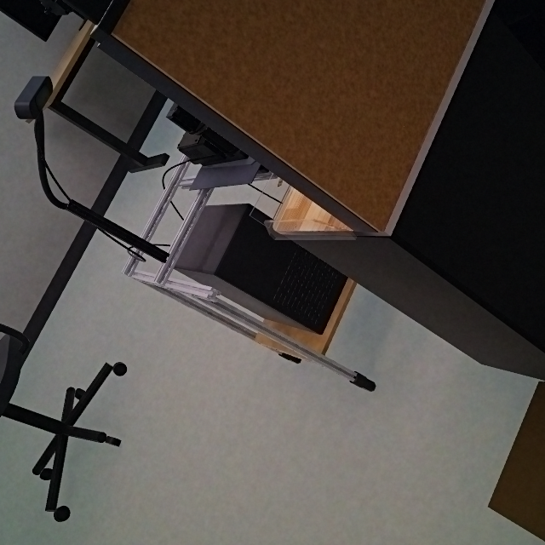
Question: Along the viewing direction, how far away is the spot at (387, 102)? Tell me briefly.
Answer: That's 664 millimetres.

Question: Find the depth of the spot at (312, 105). Tell me briefly.
Answer: Close to 612 millimetres.

Question: Can you measure the spot at (312, 105) to the spot at (387, 102)? Tell me briefly.
Answer: They're about 105 millimetres apart.

Question: I need to know which is nearer the camera, the spot at (542, 139) or the spot at (295, 331). Tell me briefly.
Answer: The closer one is the spot at (542, 139).

Question: What depth would a depth sensor at the camera report for the spot at (399, 88)? Tell me briefly.
Answer: About 671 millimetres.

Question: please estimate depth for the spot at (277, 26)
Tell me briefly.
Answer: Estimated at 583 millimetres.

Question: What depth does the camera see the spot at (9, 372) at? Tell me briefly.
Answer: Depth: 2075 millimetres.

